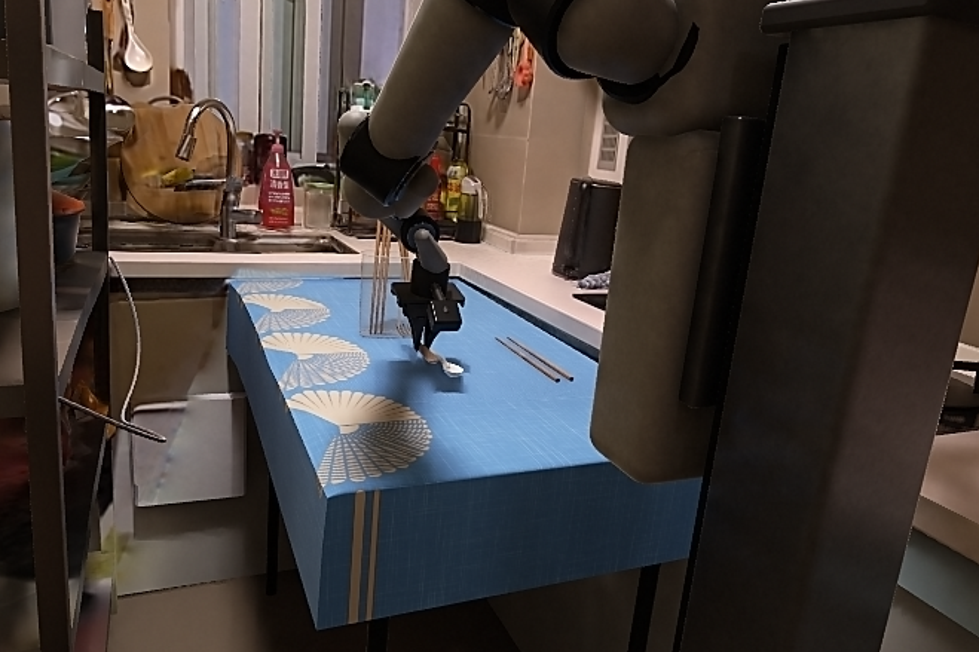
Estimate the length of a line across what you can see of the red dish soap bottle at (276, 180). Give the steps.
Real size ≈ 26.9 cm
Edge pixels: (276, 129), (276, 225)
Apparent size = 225 - 129 = 96 px
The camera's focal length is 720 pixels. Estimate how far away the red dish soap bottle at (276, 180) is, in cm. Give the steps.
Depth = focal length · real size / apparent size = 720 · 26.9 / 96 = 201.8 cm
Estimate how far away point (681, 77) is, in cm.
51.0
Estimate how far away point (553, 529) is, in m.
0.852
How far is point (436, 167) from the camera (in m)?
2.169
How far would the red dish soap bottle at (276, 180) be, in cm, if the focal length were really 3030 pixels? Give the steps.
Depth = focal length · real size / apparent size = 3030 · 26.9 / 96 = 849.0 cm
